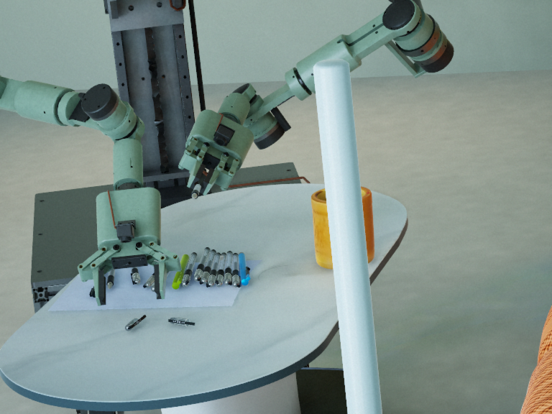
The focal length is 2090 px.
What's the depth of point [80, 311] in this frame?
Maybe 3.2 m.

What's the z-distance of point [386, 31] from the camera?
Its depth is about 3.5 m.

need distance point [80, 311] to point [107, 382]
About 0.3 m apart.

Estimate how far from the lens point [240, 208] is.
Its depth is about 3.7 m.

